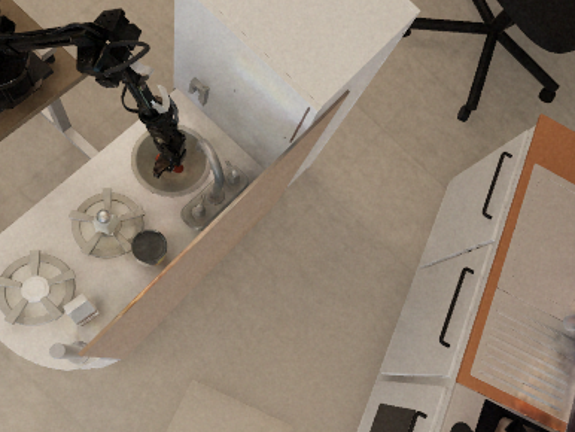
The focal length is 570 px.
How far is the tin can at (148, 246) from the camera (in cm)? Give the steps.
Real size ≈ 7.1 cm
Edges: (148, 229), (148, 266)
Size in the image = 266 - 229 = 37 px
Distance = focal length · real size / size in the image = 570 · 7.1 / 37 = 109.4 cm
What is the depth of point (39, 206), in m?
1.095
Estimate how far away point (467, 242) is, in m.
1.502
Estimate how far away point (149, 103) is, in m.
0.929
